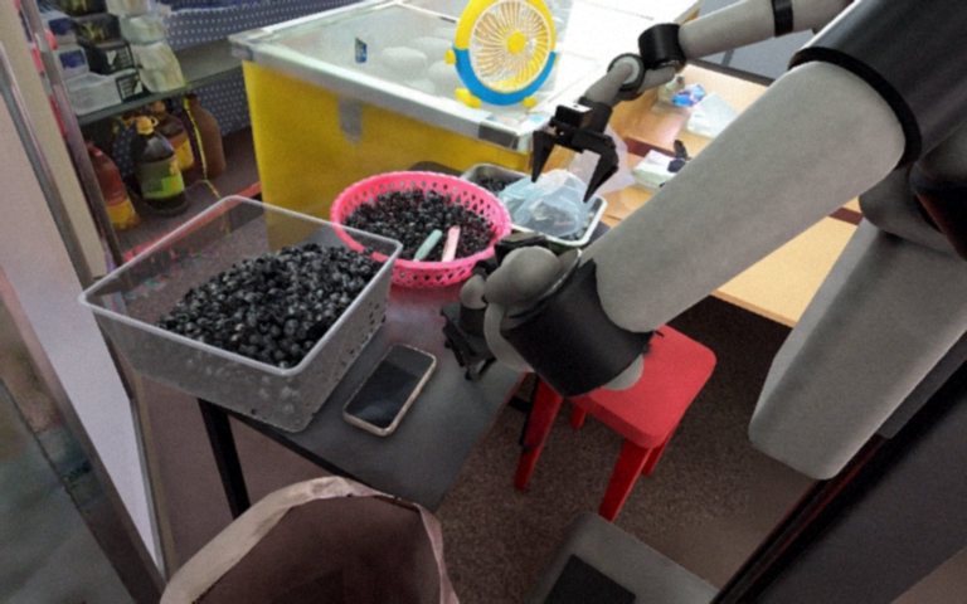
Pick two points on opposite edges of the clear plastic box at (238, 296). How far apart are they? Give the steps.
Real size ≈ 32.6 cm
Opposite edges: (134, 258), (366, 344)
Size in pixels = √((366 − 134)² + (344 − 258)²) = 247 px
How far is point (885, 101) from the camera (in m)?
0.286
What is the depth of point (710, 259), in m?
0.318
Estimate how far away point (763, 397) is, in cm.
63.3
